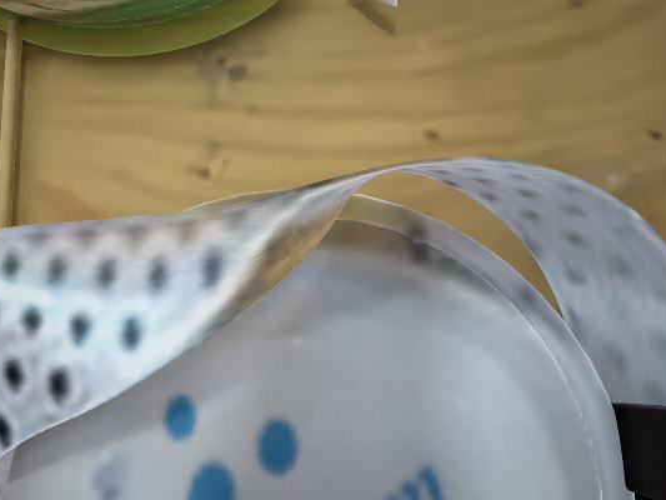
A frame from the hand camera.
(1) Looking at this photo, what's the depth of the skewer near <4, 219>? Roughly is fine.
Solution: roughly 0.14 m
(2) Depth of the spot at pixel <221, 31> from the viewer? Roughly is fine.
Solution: roughly 0.15 m
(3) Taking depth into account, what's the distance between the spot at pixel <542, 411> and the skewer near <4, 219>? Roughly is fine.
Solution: roughly 0.11 m
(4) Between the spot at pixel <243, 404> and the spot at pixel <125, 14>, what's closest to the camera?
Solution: the spot at pixel <243, 404>
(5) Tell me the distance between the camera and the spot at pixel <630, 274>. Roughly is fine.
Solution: roughly 0.09 m
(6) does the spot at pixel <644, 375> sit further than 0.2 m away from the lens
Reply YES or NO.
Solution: NO
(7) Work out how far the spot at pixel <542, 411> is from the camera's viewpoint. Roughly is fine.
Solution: roughly 0.09 m
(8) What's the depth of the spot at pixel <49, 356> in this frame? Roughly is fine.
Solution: roughly 0.07 m
